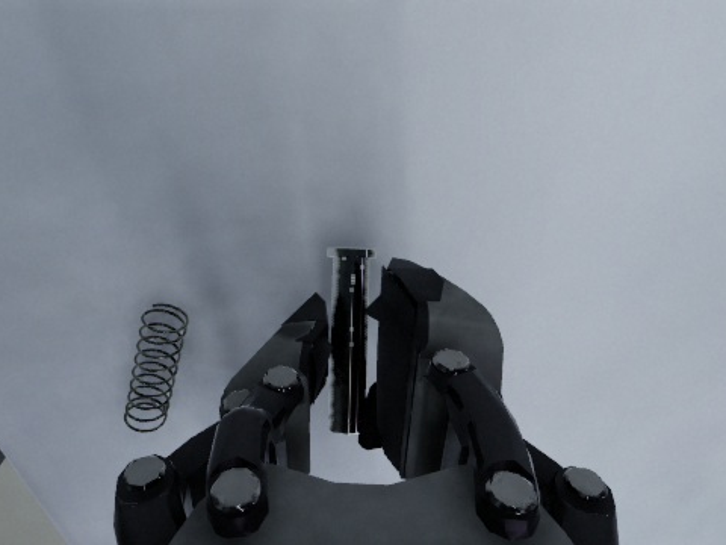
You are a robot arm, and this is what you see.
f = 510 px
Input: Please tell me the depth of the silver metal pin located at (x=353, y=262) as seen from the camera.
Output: 0.156 m
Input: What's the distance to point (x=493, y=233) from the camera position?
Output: 0.200 m
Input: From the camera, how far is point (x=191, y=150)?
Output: 0.155 m
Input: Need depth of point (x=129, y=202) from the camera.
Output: 0.158 m
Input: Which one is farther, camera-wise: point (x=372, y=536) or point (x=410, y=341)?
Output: point (x=410, y=341)
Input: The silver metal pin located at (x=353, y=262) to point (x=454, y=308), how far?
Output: 0.045 m
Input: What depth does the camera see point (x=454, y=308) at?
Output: 0.120 m
